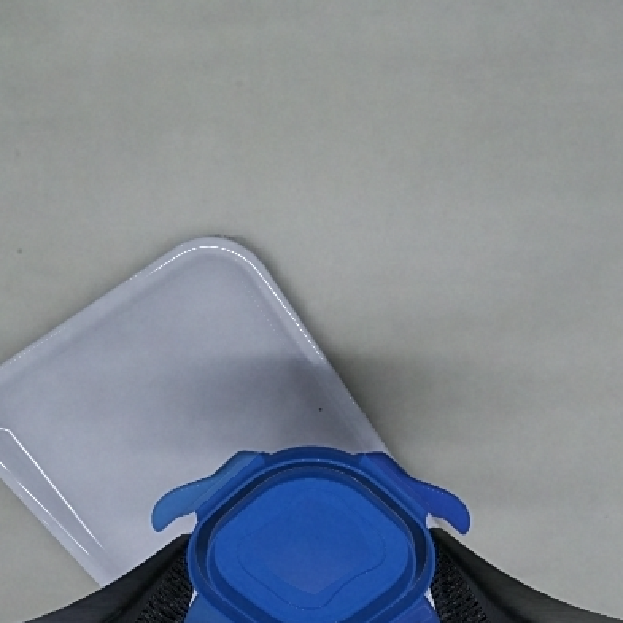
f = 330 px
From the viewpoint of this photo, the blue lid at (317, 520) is 125 mm away.
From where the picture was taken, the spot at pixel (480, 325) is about 179 mm away.
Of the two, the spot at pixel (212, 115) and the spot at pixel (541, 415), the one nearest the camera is the spot at pixel (212, 115).
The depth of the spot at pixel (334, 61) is 146 mm.
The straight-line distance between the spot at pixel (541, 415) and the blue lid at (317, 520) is 147 mm.
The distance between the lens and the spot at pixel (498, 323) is 179 mm.
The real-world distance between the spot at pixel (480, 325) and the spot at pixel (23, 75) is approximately 260 mm.
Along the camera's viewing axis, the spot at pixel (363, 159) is 158 mm out.
